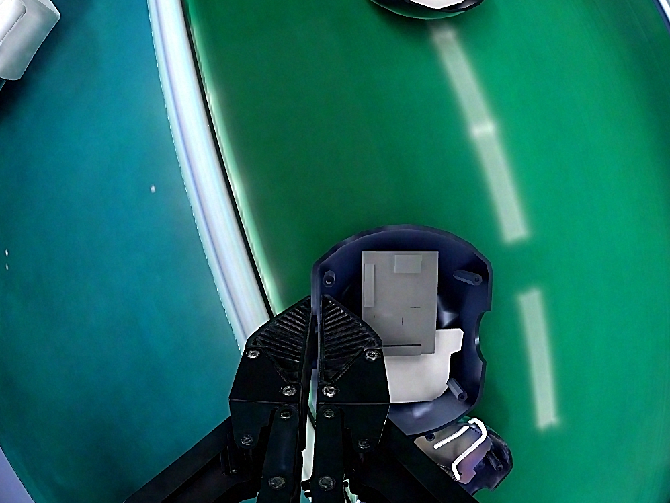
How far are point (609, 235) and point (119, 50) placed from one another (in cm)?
42.7

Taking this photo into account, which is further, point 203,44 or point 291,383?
point 203,44

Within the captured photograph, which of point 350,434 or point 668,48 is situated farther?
point 668,48

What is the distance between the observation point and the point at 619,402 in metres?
0.25

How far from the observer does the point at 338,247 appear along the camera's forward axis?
16.3 cm

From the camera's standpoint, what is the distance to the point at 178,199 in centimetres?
22.5

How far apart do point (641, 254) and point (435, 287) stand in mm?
232

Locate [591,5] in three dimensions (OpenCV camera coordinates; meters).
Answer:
(0.246, -0.236, 0.221)

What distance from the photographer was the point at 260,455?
97 millimetres

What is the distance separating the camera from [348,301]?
207mm

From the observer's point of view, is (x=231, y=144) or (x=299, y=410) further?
(x=231, y=144)

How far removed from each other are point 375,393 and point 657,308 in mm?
326

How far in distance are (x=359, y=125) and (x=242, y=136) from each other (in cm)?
8.0

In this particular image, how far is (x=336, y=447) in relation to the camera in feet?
0.30

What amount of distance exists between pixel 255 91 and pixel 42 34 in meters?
0.20

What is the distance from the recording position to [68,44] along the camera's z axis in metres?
0.21

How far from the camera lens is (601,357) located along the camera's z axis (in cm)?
24.3

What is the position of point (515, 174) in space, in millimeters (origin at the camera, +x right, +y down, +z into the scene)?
(131, -56, 232)

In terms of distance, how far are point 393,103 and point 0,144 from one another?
35.3cm

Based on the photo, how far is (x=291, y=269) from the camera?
0.23 m

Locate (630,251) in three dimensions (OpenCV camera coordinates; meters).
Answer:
(0.259, 0.001, 0.238)
